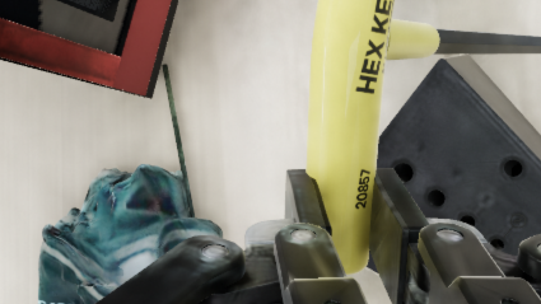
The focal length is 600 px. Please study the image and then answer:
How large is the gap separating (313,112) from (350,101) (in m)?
0.01

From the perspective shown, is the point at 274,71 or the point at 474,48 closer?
the point at 474,48

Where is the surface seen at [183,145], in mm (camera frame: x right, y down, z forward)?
(-69, -5, 475)

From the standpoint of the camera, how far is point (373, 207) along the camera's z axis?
0.16 m

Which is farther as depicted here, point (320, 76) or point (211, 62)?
point (211, 62)

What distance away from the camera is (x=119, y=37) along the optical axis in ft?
1.35

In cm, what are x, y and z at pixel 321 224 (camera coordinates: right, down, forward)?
(1.1, 1.6, 13.4)

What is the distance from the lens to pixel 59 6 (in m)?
0.36

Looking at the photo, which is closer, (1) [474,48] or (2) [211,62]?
(1) [474,48]

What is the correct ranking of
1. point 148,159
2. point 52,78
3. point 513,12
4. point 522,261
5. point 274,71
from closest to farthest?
point 522,261, point 513,12, point 274,71, point 148,159, point 52,78

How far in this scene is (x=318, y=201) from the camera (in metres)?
0.14

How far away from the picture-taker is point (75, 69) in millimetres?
382

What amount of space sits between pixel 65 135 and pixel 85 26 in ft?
0.58

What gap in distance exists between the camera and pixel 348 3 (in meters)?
0.14

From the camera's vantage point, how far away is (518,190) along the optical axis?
12.98 inches

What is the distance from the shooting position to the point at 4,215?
563mm

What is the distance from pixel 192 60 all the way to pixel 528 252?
387mm

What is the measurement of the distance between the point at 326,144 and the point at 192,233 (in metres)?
0.29

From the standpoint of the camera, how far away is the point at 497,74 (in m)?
0.37

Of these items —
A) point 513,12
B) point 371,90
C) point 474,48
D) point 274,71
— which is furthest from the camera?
point 274,71

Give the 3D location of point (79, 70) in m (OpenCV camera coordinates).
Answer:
(-0.125, -0.053, 0.385)

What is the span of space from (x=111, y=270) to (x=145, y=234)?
34mm
